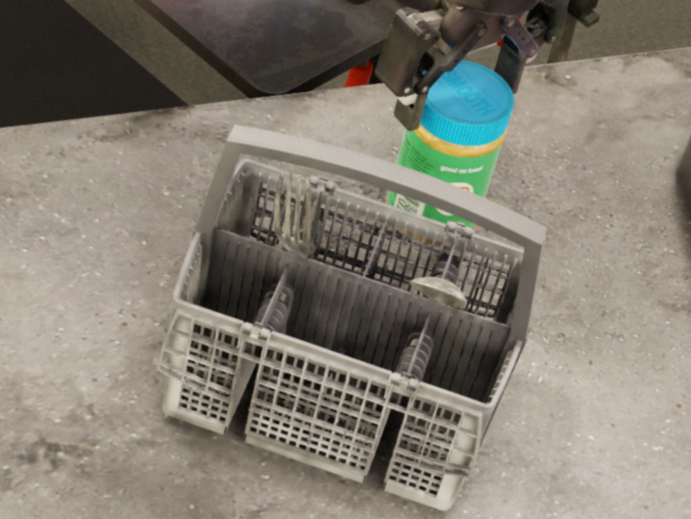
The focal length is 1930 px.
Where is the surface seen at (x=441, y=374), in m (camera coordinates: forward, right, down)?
(1.312, 0.065, 0.078)

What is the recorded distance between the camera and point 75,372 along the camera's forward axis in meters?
1.329

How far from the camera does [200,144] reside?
150.8 cm

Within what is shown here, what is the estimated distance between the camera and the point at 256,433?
1.299m

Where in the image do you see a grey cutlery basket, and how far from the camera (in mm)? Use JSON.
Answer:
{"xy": [228, 274], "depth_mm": 1305}

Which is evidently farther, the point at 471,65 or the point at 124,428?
the point at 471,65

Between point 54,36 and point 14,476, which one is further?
point 54,36

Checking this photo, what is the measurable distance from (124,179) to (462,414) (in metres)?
0.382

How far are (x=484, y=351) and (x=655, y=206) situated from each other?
327mm

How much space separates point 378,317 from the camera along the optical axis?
4.239 feet

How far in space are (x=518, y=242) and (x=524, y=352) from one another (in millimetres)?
230

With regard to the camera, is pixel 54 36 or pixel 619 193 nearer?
pixel 619 193

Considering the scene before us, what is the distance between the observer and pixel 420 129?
1406 millimetres

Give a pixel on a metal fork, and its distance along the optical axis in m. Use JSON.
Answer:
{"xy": [300, 247], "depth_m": 1.243}

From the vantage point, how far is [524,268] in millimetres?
1214

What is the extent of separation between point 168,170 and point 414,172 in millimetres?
330

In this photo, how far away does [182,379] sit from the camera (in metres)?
1.272

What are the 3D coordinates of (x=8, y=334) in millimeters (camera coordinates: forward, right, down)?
(1341, -235, 53)

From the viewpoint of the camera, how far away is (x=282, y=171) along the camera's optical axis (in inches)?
47.57
